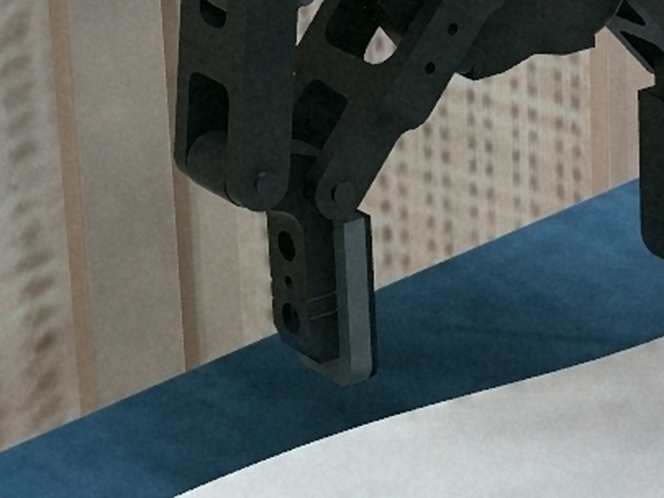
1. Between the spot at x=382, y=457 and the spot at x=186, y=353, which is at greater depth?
The spot at x=186, y=353
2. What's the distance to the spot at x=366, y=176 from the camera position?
About 73.5 centimeters
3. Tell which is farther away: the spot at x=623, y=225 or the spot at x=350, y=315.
The spot at x=623, y=225
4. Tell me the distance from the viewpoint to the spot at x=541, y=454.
About 70.8 centimeters
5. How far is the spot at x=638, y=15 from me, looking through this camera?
About 77.1 centimeters
